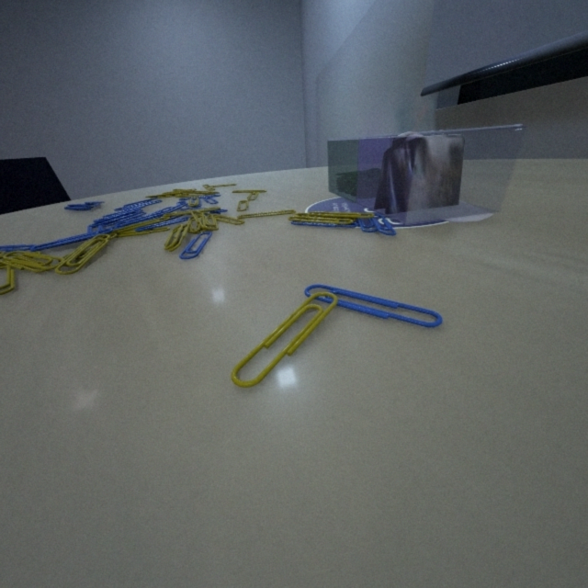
[request] Looking at the picture, what's the actual width of the clear divided box? [m]
[reply] Something like 0.054 m.
[request] Distance, the yellow paper clip at (x=282, y=326) to the clear divided box at (x=431, y=187)? [m]
[reply] It comes to 0.144 m.
[request] I need the length of the clear divided box. [m]
[reply] I'd put the clear divided box at 0.165 m.
[request] Please compare the yellow paper clip at (x=282, y=326) and the blue paper clip at (x=86, y=236) and say which is nearer to the camera.
[reply] That would be the yellow paper clip.
[request] Checking: how far is the clear divided box from my camera right now? [m]
[reply] Roughly 0.174 m.
